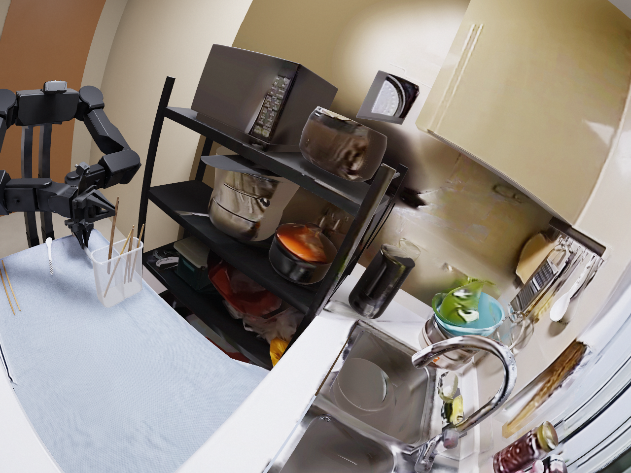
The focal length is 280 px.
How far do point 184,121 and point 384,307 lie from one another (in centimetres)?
102.3

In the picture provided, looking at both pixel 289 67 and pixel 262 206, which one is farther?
pixel 262 206

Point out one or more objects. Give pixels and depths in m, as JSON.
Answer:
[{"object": "black kettle", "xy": [364, 293], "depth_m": 0.947}, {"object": "microwave oven", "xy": [234, 100], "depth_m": 0.810}, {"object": "brown rice cooker", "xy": [359, 160], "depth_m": 0.741}, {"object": "black casserole", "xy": [310, 255], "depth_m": 0.913}, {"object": "green bowl", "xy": [465, 308], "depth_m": 0.826}]

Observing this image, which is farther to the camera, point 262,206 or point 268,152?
point 262,206

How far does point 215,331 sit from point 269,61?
43.43 inches

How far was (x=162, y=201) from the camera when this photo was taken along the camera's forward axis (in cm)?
108.8

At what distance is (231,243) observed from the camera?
1043mm

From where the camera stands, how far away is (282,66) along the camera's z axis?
71.7cm

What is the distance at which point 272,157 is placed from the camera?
0.817 m

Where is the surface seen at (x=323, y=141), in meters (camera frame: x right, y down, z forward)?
(0.022, -0.262, 0.730)

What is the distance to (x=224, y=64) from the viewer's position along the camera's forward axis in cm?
78.9

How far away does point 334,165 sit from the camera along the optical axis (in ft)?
2.458

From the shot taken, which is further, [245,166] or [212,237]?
[212,237]

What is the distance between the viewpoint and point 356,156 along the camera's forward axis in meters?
0.734

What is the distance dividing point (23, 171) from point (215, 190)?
91.0 centimetres

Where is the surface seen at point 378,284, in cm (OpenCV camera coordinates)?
(21.4, 16.2, 91.0)

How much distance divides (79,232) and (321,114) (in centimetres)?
81.5

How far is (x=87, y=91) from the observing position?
73.4cm
